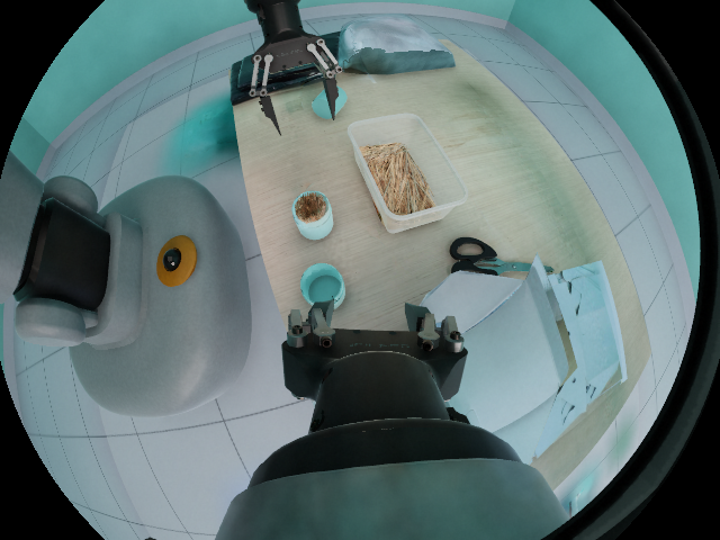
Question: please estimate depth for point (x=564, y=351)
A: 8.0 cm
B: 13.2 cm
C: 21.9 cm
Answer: C: 21.9 cm

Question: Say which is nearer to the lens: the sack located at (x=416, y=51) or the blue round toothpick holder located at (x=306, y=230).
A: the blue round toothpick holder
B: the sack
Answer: A: the blue round toothpick holder

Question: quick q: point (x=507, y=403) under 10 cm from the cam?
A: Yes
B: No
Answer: B: No

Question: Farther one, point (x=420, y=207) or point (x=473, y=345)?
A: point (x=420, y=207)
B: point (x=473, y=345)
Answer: A: point (x=420, y=207)

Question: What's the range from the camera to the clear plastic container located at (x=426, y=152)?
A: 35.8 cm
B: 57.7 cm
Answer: A: 35.8 cm

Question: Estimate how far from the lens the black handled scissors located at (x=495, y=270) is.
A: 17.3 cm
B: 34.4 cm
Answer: B: 34.4 cm

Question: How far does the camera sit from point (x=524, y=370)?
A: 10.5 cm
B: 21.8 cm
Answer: B: 21.8 cm

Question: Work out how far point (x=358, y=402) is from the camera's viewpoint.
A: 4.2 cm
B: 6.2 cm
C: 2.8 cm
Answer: B: 6.2 cm

